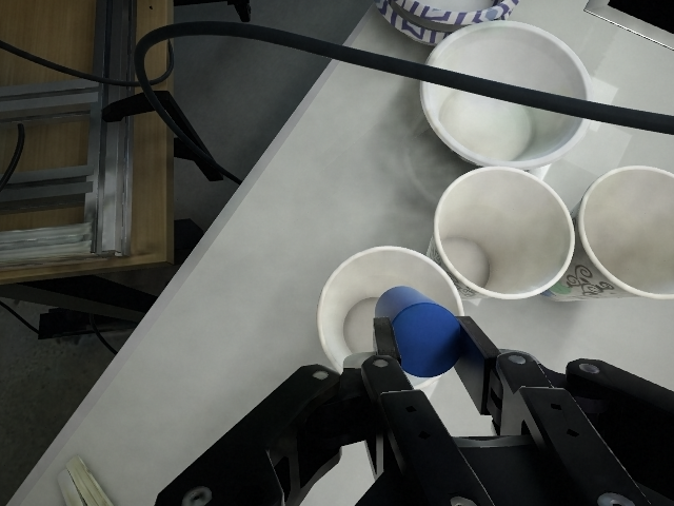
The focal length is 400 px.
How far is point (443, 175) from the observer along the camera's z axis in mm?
387

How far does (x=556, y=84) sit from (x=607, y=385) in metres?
0.354

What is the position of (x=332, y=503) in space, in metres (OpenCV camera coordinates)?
(-0.004, 0.198, 0.315)

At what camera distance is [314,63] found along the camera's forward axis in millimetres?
1476

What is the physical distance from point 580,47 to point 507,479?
490 millimetres

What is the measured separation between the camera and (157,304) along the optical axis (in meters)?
0.359

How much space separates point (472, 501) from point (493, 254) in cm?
30.4

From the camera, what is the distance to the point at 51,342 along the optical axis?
48.33 inches

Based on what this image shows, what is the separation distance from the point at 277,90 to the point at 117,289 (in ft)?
3.066

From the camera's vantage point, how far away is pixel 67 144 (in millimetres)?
539

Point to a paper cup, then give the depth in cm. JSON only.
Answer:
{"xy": [529, 249], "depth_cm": 29.4}

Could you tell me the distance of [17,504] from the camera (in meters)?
0.319

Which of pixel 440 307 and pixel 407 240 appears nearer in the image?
pixel 440 307

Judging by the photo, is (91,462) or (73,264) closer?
(91,462)

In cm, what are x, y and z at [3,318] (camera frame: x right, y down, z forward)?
(-103.4, 20.4, 124.9)

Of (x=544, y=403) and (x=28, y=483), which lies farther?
(x=28, y=483)

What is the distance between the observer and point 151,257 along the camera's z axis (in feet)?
1.627

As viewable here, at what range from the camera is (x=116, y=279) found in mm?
1275

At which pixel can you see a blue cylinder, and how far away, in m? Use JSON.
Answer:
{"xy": [415, 320], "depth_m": 0.154}
